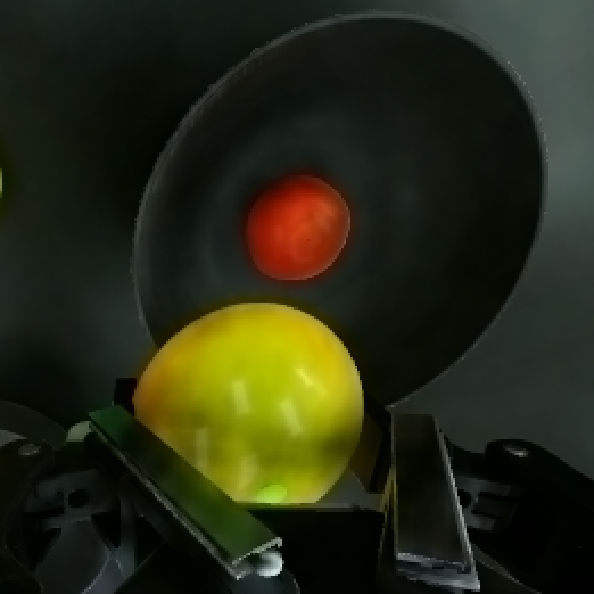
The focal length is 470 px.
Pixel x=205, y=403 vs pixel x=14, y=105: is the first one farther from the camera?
nope

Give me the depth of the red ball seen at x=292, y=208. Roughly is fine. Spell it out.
twenty-three centimetres

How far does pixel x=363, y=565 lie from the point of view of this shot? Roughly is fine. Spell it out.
nine centimetres

